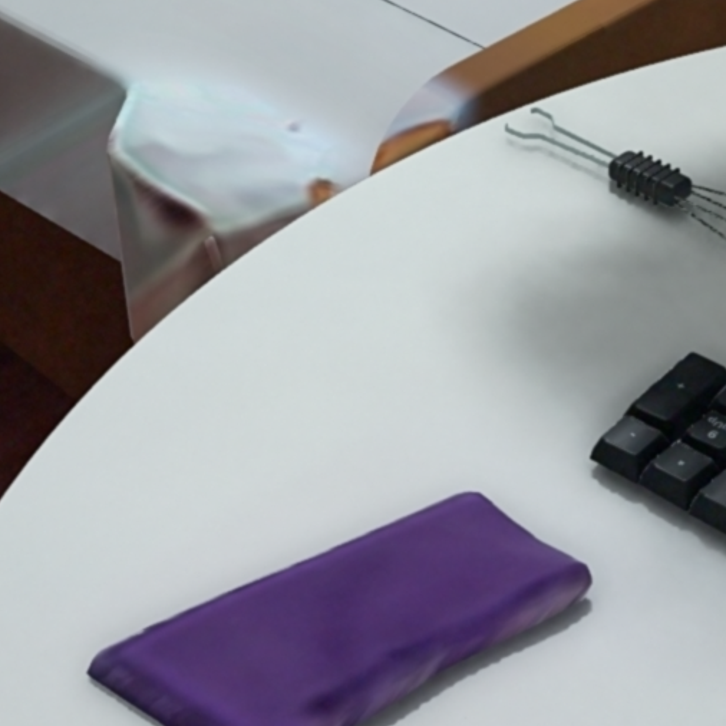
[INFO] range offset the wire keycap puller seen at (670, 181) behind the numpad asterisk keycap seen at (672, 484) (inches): 4.5
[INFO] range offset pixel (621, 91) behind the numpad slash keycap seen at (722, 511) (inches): 7.4
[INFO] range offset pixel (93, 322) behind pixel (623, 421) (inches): 38.1
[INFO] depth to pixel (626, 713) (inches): 23.1
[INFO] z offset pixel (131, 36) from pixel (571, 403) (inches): 29.8
